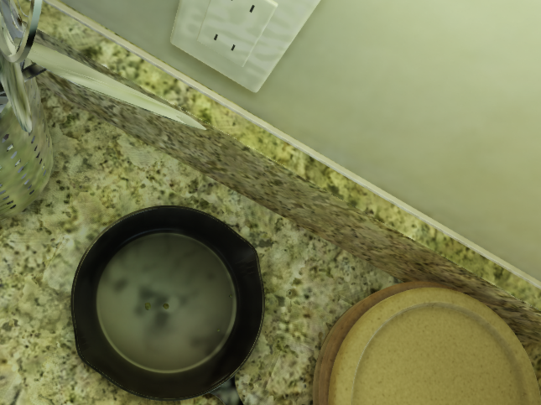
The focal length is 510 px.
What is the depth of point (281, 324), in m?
0.470
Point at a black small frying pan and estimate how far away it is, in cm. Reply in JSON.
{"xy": [170, 335], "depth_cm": 43.8}
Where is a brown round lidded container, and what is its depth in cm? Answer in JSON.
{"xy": [425, 380], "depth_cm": 41.8}
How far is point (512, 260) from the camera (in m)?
0.424
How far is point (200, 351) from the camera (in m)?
0.442
